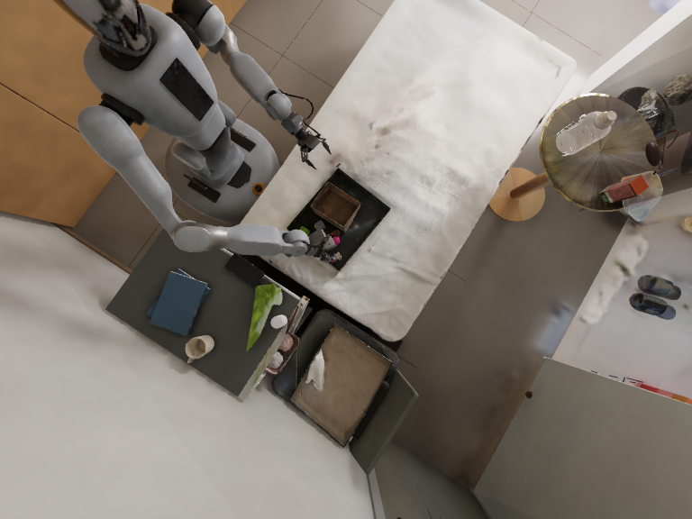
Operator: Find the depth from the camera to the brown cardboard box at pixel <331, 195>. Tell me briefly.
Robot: About 1.51 m.
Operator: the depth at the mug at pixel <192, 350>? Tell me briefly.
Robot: Looks like 1.16 m.
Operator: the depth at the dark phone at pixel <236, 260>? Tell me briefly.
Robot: Roughly 1.24 m.
